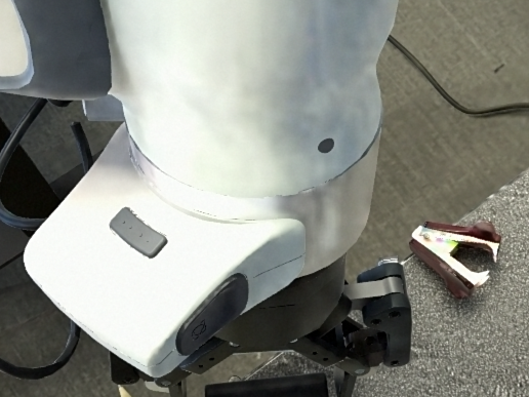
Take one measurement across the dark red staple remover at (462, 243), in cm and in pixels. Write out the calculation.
True span ~ 4.9 cm
Edge pixels: (435, 270), (487, 220)
Apparent span = sqrt((487 - 435)**2 + (270 - 220)**2) = 72 px
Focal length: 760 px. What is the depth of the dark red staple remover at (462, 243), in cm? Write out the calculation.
Distance = focal length * true span / apparent span = 760 * 4.9 / 72 = 51.7 cm
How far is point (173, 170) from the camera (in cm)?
23.7
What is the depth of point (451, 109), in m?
1.53
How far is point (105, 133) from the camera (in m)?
1.47
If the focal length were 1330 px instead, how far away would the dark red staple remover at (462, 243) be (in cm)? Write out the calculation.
Distance = focal length * true span / apparent span = 1330 * 4.9 / 72 = 90.5 cm
